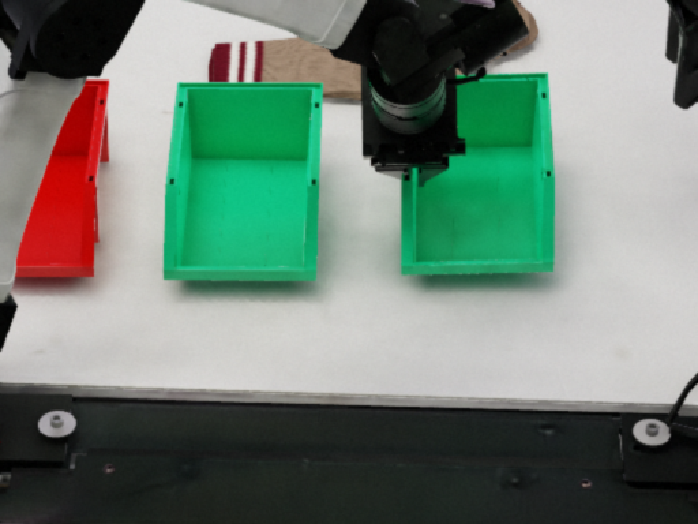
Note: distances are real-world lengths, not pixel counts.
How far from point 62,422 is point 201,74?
1.537ft

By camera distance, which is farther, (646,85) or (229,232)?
(646,85)

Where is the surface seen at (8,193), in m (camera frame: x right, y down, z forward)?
(-0.235, -0.048, 1.773)

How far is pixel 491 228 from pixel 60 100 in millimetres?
477

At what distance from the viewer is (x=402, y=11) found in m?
1.83

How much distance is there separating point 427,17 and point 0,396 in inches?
16.87

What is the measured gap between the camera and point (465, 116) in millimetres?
2148

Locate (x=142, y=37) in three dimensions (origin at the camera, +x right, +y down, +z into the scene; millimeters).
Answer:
(-185, -201, 2304)

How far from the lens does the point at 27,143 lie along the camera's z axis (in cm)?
175.4

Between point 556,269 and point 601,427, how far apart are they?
179 millimetres

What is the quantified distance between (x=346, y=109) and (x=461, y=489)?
1.525 feet

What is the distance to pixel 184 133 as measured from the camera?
2095 millimetres

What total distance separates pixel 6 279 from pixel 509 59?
25.29 inches

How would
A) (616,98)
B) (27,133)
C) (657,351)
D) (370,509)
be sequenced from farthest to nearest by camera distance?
(616,98), (657,351), (370,509), (27,133)

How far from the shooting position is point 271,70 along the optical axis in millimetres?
2253

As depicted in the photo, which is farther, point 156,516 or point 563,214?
point 563,214

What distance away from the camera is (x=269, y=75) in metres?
2.25

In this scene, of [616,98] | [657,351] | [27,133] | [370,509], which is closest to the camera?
[27,133]

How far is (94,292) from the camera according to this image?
2.04 metres

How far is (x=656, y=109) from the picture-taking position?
2.24 m

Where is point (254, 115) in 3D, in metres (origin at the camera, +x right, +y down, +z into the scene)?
(-0.079, -0.122, 2.138)

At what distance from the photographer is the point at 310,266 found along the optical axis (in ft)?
6.63

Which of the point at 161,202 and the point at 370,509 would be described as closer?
the point at 370,509
